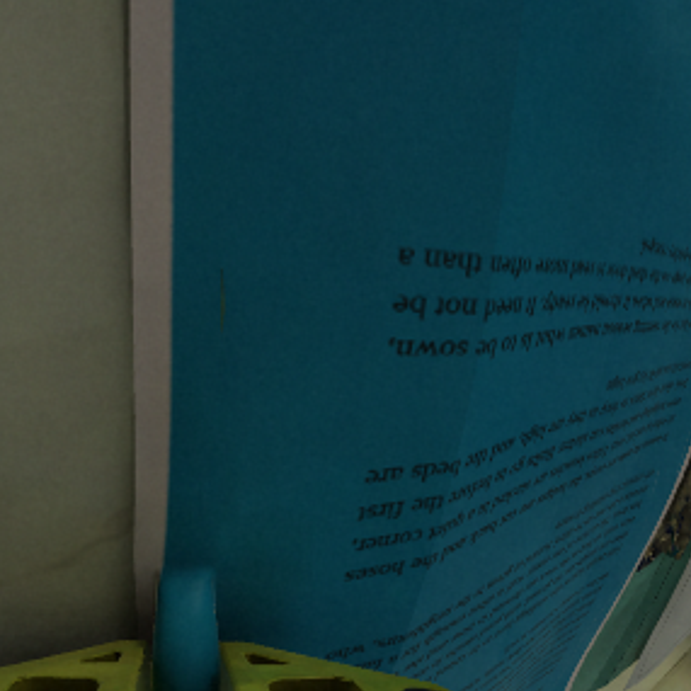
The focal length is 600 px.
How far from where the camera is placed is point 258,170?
66 millimetres

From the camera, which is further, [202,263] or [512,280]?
[512,280]

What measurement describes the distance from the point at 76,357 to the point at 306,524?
4.2cm

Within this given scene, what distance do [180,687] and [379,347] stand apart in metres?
0.053

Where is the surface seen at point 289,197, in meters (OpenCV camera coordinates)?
(-0.006, -0.017, 0.069)

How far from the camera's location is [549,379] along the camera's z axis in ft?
0.363

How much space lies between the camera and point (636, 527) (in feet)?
0.654

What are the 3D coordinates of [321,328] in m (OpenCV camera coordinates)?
(-0.003, -0.002, 0.077)

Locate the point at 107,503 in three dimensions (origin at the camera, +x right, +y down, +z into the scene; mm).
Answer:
(-31, 20, 71)

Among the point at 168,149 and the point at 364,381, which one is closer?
the point at 168,149

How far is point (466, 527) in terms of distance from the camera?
10.7 centimetres

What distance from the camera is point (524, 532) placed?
131 mm

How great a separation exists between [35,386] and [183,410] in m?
0.019

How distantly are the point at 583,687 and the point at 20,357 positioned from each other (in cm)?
32.3

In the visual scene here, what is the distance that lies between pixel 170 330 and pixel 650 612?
317mm

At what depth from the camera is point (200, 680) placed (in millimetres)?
70

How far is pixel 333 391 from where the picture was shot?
8.0 centimetres

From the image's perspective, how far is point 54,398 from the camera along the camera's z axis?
6.3cm

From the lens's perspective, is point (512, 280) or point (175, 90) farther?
point (512, 280)

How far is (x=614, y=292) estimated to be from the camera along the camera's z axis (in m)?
0.121

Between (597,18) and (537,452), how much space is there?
8.1 cm
